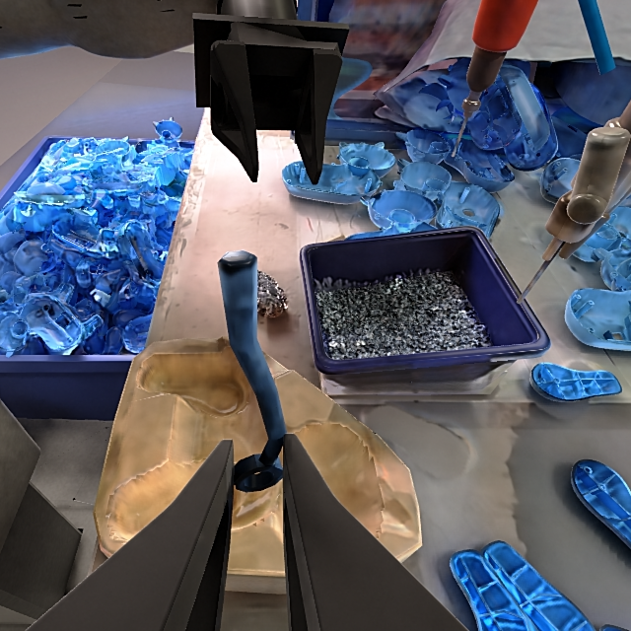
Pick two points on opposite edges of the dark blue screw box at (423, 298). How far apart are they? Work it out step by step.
Physical span ≈ 14.6 cm
Edges: (416, 231), (435, 393)
Span in pixels = √((435 - 416)² + (393 - 231)²) = 163 px
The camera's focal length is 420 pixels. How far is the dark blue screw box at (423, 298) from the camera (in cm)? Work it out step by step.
Distance from the camera = focal length × physical span / span in pixels = 420 × 14.6 / 163 = 37.6 cm
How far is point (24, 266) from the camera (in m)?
0.738
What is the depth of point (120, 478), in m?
0.250
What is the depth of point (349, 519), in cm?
6.7
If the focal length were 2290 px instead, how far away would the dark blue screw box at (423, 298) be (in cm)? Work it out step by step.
Distance from the camera = focal length × physical span / span in pixels = 2290 × 14.6 / 163 = 205.1 cm
